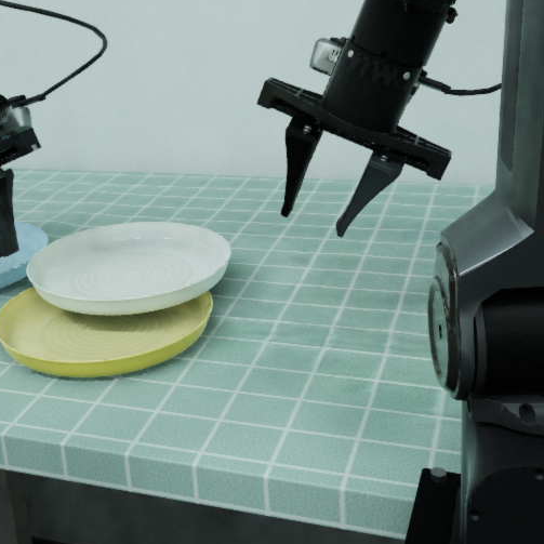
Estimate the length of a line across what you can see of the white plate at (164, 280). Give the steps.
Physical span ≈ 18.2 cm
Edge pixels: (30, 280), (230, 255)
Span in pixels = √((230 − 30)² + (280 − 255)²) = 202 px
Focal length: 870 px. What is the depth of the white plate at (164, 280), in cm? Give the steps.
Depth = focal length × physical span / span in pixels = 870 × 18.2 / 202 = 78.4 cm
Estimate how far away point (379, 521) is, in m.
0.514
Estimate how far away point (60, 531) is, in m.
1.481
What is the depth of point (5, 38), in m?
1.208
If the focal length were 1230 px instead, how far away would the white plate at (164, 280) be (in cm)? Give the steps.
Depth = focal length × physical span / span in pixels = 1230 × 18.2 / 202 = 110.8 cm
